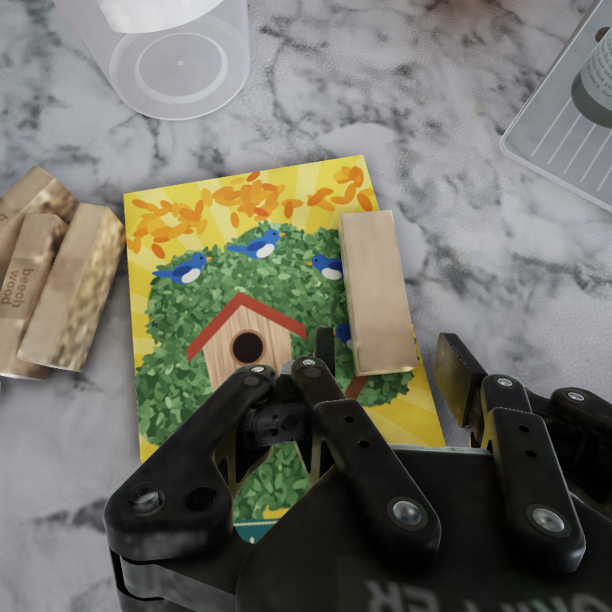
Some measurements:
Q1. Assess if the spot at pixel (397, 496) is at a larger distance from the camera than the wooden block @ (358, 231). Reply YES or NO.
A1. NO

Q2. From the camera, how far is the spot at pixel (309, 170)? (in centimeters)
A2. 21 centimeters

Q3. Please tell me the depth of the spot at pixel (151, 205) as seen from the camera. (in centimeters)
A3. 20 centimeters

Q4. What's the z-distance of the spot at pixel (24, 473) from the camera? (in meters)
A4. 0.17 meters

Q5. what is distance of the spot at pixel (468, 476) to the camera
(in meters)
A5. 0.09 meters

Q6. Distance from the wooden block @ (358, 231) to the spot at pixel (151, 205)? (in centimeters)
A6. 11 centimeters

